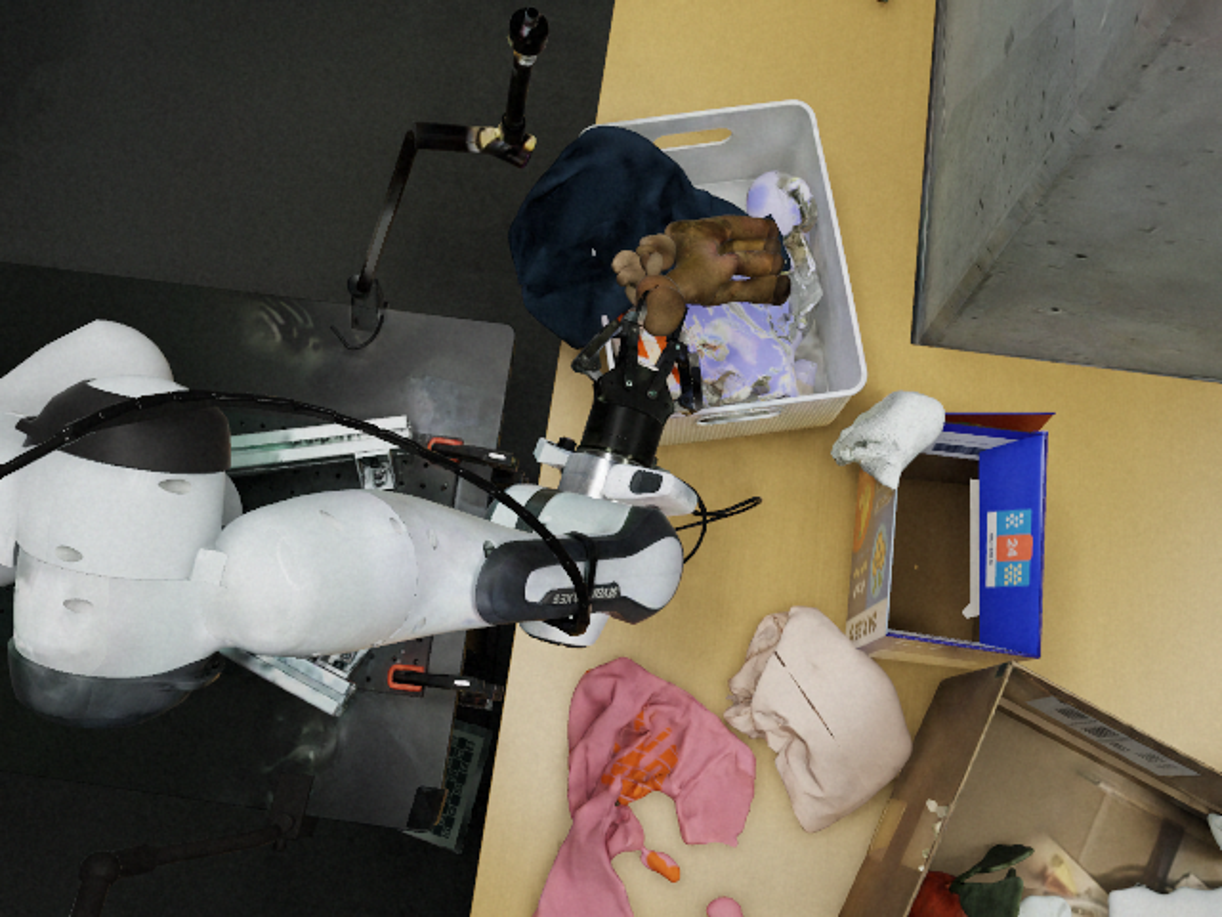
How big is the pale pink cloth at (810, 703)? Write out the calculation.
True size: about 23.3 cm
Opposite edges: (756, 627), (875, 794)
Size in the image = sqrt((875 - 756)^2 + (794 - 627)^2) = 205 px
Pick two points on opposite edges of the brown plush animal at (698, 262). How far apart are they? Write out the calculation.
True size: about 10.0 cm
Opposite edges: (687, 220), (710, 307)
Size in the image = sqrt((710 - 687)^2 + (307 - 220)^2) = 90 px
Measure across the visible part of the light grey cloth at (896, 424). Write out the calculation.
True size: about 10.3 cm
Opposite edges: (861, 469), (922, 393)
Size in the image = sqrt((922 - 861)^2 + (469 - 393)^2) = 97 px
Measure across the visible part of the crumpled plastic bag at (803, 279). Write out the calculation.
True size: about 11.9 cm
Opposite edges: (798, 233), (809, 330)
Size in the image = sqrt((809 - 798)^2 + (330 - 233)^2) = 98 px
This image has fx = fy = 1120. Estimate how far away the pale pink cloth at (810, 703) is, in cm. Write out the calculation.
Depth = focal length * true size / size in the image = 1120 * 23.3 / 205 = 127.3 cm
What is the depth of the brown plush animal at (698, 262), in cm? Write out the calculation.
Depth = focal length * true size / size in the image = 1120 * 10.0 / 90 = 124.4 cm
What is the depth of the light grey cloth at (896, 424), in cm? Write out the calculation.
Depth = focal length * true size / size in the image = 1120 * 10.3 / 97 = 118.9 cm
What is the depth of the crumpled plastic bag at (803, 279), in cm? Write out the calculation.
Depth = focal length * true size / size in the image = 1120 * 11.9 / 98 = 136.0 cm
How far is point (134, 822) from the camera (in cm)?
203.6
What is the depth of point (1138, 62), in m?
0.871
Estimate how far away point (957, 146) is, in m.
1.397
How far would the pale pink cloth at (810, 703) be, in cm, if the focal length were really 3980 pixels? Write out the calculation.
Depth = focal length * true size / size in the image = 3980 * 23.3 / 205 = 452.4 cm
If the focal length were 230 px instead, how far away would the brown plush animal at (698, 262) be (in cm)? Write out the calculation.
Depth = focal length * true size / size in the image = 230 * 10.0 / 90 = 25.6 cm
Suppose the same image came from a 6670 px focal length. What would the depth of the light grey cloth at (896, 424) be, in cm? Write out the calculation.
Depth = focal length * true size / size in the image = 6670 * 10.3 / 97 = 708.3 cm
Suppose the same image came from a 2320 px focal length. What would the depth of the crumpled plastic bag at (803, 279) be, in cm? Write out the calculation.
Depth = focal length * true size / size in the image = 2320 * 11.9 / 98 = 281.7 cm
